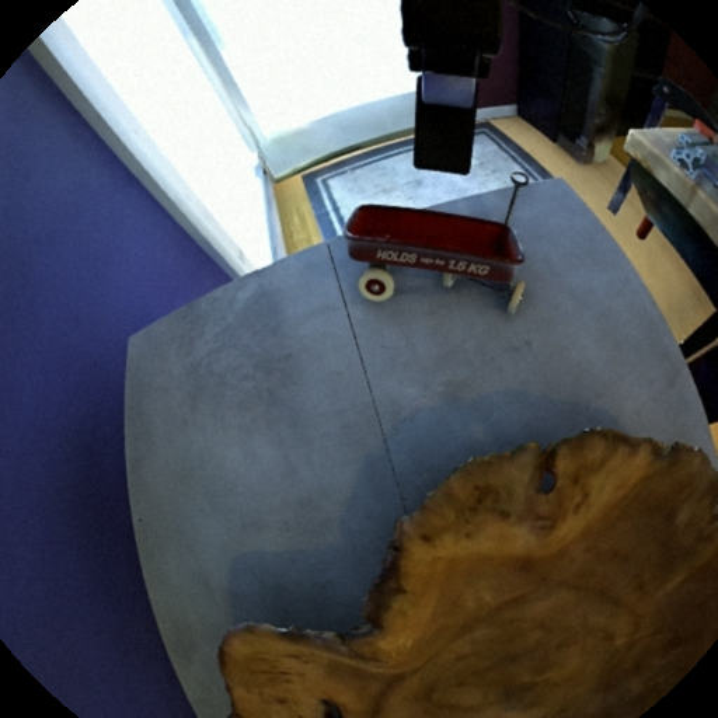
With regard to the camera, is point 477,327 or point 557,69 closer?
point 477,327

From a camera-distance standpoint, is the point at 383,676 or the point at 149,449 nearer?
the point at 383,676

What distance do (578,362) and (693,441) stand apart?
11.1cm

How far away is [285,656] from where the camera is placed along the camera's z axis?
0.342 feet

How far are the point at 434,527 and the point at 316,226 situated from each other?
53.49 inches

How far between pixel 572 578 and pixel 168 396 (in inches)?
11.63

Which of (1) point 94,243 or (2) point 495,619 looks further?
(1) point 94,243

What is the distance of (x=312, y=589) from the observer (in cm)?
14.9

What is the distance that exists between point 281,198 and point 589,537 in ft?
5.51

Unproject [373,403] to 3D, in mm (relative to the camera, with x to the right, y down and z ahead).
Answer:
(9, 26, 181)

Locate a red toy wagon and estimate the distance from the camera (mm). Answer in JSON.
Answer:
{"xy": [396, 241], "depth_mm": 150}

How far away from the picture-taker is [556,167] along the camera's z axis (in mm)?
1132

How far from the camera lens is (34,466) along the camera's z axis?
137mm

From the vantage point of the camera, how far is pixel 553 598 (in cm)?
10.5

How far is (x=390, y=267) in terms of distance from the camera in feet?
0.69

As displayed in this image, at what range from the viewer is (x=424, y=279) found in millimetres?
202

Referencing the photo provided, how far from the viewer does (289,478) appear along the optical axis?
0.18 metres

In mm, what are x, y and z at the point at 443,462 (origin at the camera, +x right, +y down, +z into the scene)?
(46, 56, 160)
